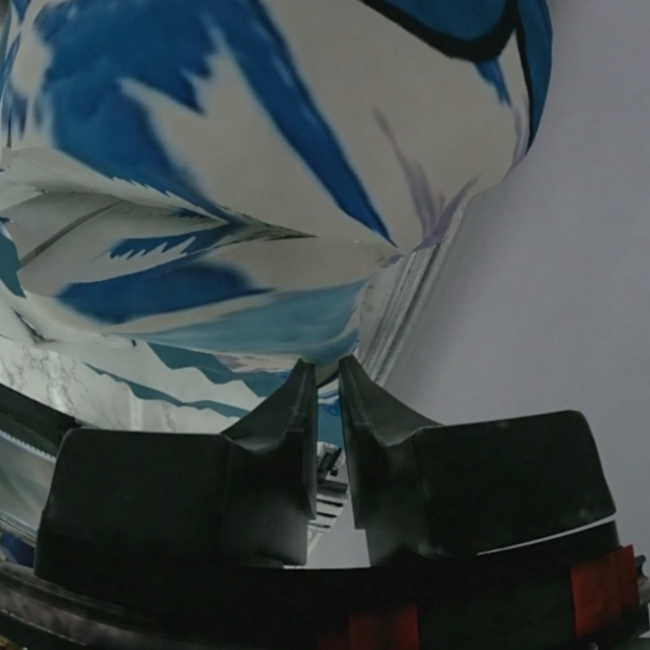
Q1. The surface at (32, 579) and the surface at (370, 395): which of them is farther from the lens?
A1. The surface at (370, 395).

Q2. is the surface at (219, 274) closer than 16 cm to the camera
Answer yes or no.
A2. Yes.

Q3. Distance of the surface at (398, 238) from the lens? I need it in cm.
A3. About 9.7 cm.

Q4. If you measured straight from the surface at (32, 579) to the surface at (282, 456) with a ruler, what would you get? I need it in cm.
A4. About 4.8 cm.

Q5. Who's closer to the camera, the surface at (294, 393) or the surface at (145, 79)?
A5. The surface at (145, 79).

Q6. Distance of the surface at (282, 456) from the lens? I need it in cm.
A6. About 6.7 cm.

